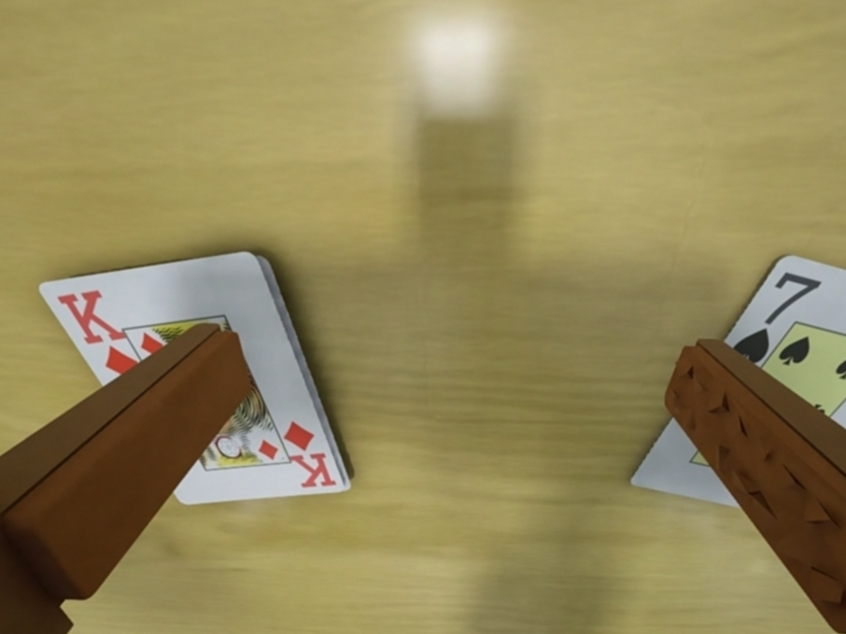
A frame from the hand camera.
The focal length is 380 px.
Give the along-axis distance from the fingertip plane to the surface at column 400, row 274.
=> Looks like 4.3 cm.
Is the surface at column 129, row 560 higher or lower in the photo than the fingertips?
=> In the photo, the surface at column 129, row 560 appears lower than the fingertips.
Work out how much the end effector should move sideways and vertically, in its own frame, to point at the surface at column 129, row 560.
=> It's 14.1 cm to the left and 13.4 cm down in the gripper's frame.
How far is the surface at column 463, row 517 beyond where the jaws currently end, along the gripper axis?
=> Approximately 4.2 cm.
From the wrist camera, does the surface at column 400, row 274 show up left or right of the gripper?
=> Should be left.
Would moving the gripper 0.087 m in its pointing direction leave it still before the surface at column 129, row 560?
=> No
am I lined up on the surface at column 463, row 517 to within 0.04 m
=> No
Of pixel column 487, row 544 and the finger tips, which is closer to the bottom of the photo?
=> Pixel column 487, row 544 is closer to the bottom edge than the finger tips.
